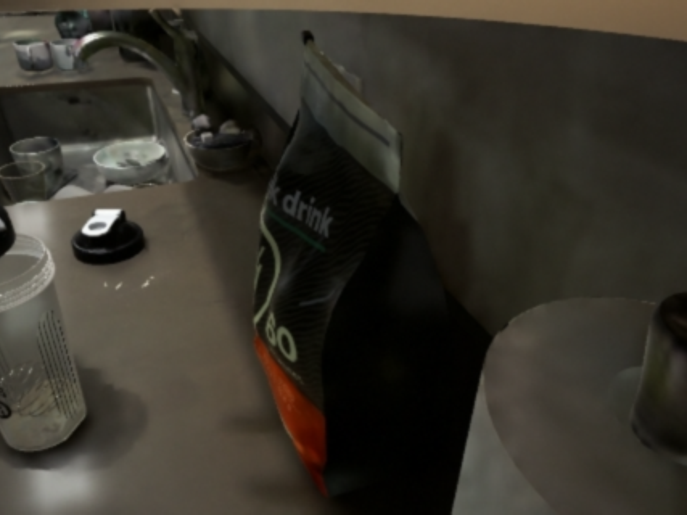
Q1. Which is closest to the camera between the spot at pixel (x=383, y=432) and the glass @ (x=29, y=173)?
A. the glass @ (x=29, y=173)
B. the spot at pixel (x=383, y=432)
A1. B

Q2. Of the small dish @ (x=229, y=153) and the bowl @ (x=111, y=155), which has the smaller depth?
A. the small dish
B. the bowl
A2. A

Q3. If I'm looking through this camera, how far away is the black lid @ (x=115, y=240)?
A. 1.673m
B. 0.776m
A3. B

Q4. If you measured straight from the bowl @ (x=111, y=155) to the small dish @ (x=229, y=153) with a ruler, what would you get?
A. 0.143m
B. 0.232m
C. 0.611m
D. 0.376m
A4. C

